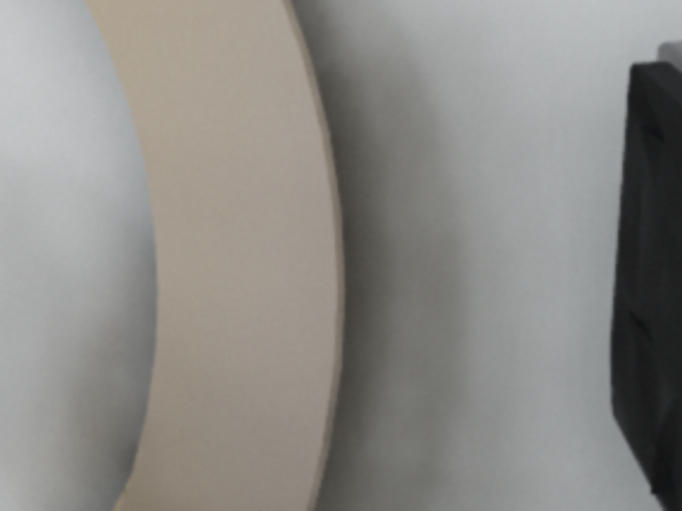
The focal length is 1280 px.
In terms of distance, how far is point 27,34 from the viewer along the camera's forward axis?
100mm

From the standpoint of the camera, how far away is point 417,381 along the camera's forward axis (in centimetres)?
10.4

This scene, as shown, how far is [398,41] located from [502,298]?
0.074 ft

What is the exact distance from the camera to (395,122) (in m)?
0.103

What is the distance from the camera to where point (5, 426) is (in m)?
0.102

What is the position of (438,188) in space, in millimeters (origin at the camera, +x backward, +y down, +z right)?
(-103, -5, 8)

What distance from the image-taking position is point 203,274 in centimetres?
7.7

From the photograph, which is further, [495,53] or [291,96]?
[495,53]

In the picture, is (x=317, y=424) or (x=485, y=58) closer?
(x=317, y=424)

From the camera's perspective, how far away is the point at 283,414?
0.078m

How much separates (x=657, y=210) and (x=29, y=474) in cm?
5.7

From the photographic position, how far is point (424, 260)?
0.340 feet

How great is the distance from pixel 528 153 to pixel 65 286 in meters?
0.039

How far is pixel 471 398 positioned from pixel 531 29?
30 millimetres

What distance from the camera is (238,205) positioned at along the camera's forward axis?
0.252 feet

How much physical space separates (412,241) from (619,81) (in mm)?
21

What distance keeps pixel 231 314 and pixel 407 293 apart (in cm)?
2.9

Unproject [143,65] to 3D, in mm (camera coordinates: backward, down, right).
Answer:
(-76, -11, -12)

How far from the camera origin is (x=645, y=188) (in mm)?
72

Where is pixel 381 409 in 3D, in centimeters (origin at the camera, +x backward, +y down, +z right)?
(-10.4, 1.3, 0.3)

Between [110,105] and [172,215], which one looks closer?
[172,215]
